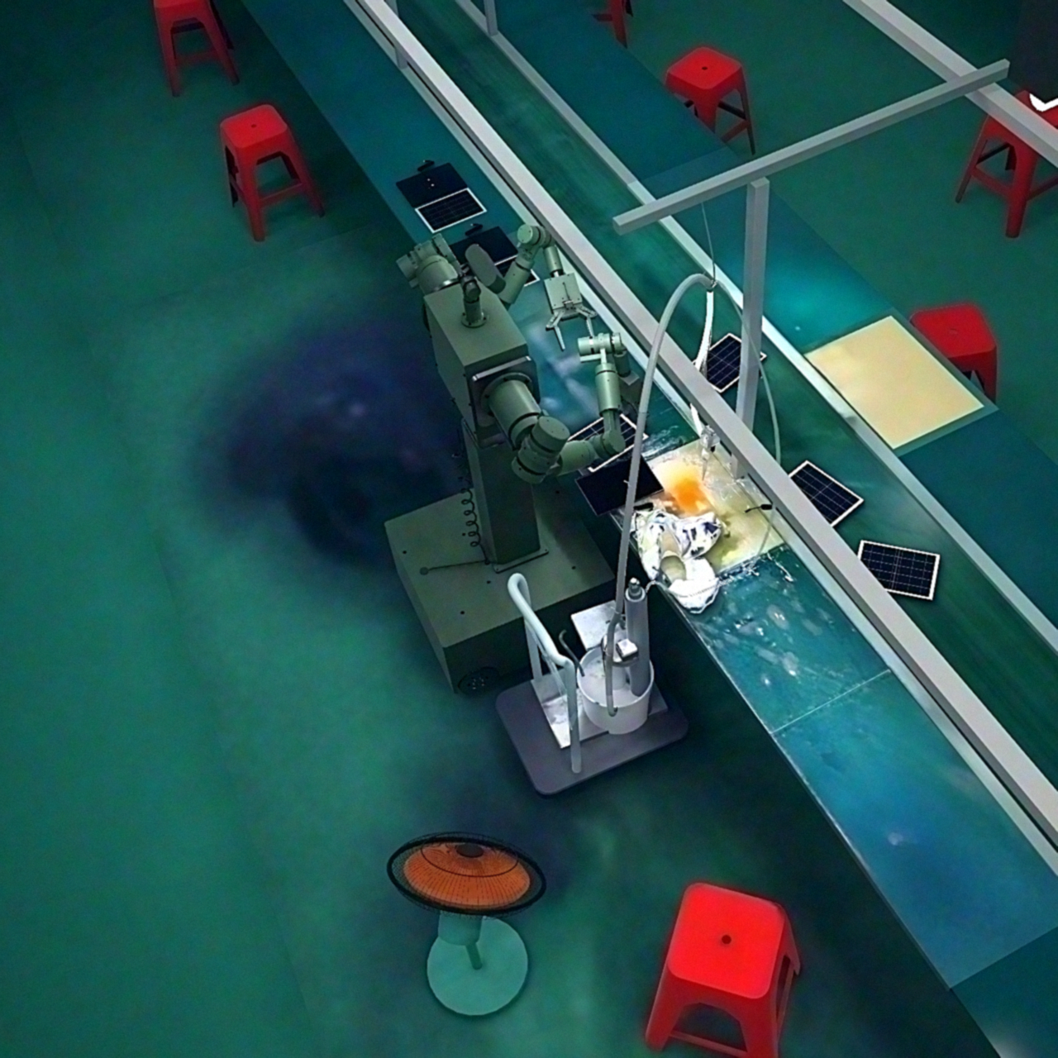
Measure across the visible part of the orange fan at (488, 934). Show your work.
True span ≈ 49.8 cm
Endpoints: (449, 831), (514, 1000)
Span in pixels = √((514 − 449)² + (1000 − 831)²) = 181 px
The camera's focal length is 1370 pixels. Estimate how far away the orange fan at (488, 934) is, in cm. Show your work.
Distance from the camera = focal length × true span ÷ span in pixels = 1370 × 49.8 ÷ 181 = 376.9 cm
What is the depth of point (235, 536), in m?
4.851
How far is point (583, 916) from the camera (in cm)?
386.9
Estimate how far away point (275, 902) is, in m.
3.982
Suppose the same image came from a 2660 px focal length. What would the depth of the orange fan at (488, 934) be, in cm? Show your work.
Distance from the camera = focal length × true span ÷ span in pixels = 2660 × 49.8 ÷ 181 = 731.9 cm
